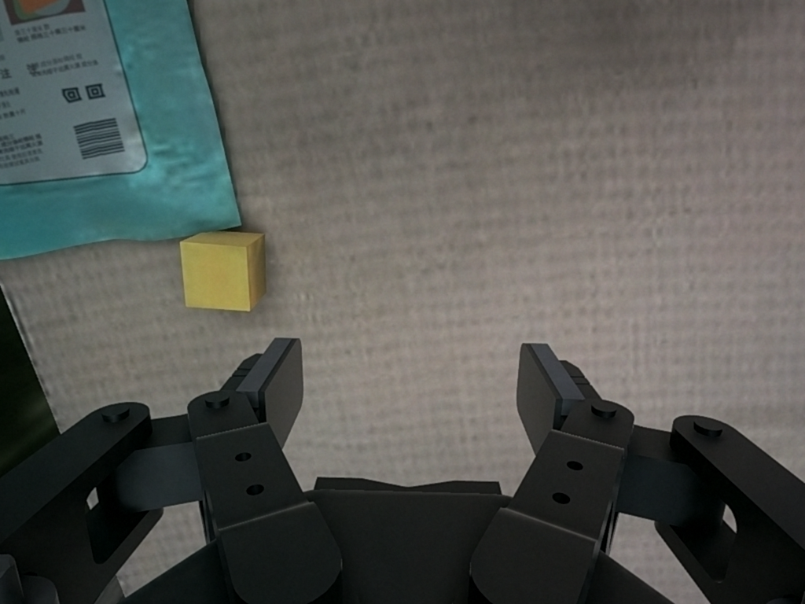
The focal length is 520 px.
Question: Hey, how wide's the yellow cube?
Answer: 1.8 in, roughly.

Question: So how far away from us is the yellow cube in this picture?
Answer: The depth is 10.4 in.

